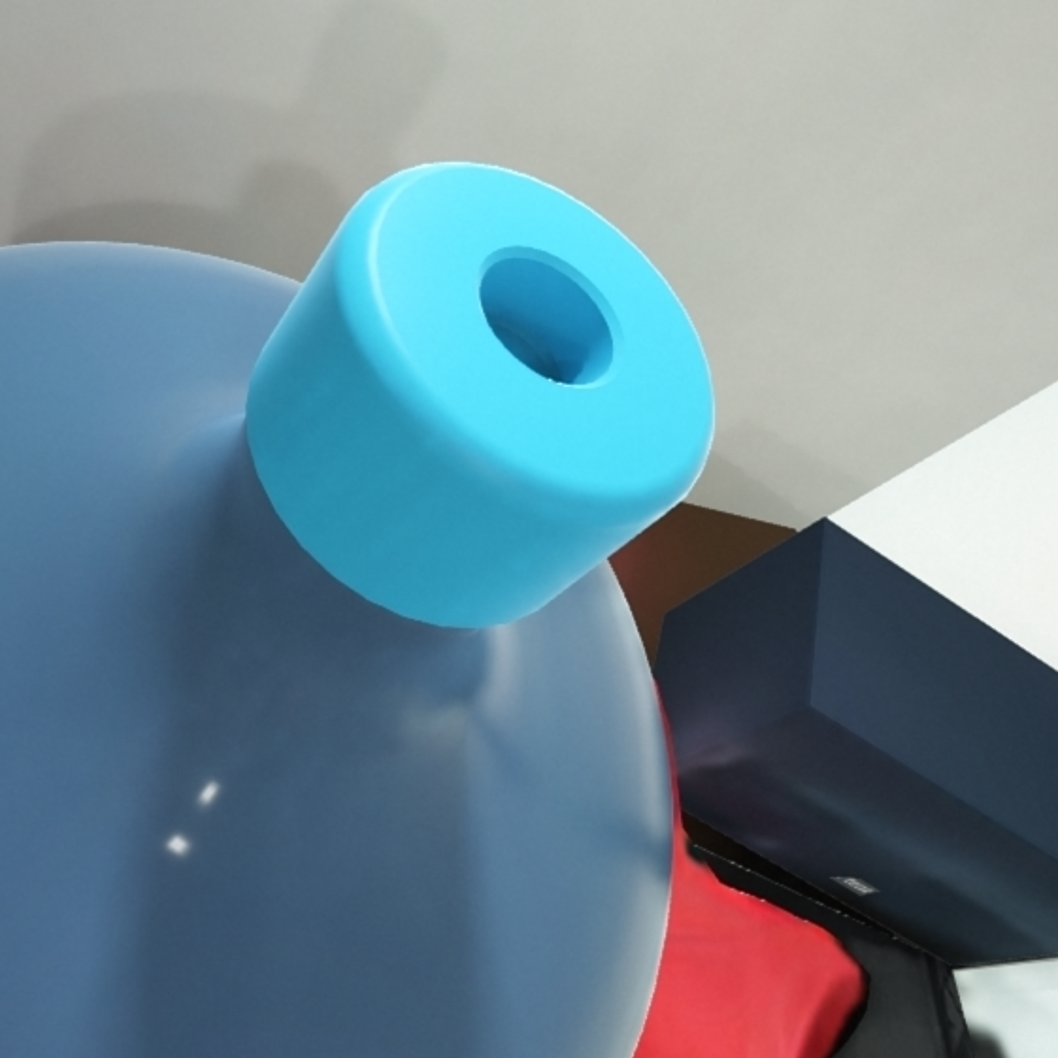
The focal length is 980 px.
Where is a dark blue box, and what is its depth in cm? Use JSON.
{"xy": [798, 762], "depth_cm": 59.7}
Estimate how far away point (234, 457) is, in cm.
14.9
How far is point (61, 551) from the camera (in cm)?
17.4
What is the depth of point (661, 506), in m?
0.118
